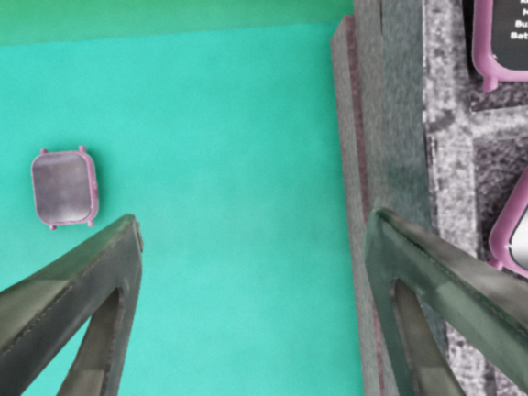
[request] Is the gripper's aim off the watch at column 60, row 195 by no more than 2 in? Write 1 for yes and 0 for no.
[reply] 0
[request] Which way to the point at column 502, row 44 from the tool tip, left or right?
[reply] right
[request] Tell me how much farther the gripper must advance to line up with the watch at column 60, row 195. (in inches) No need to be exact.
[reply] 4 in
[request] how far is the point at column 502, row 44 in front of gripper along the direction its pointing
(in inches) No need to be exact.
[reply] 2 in
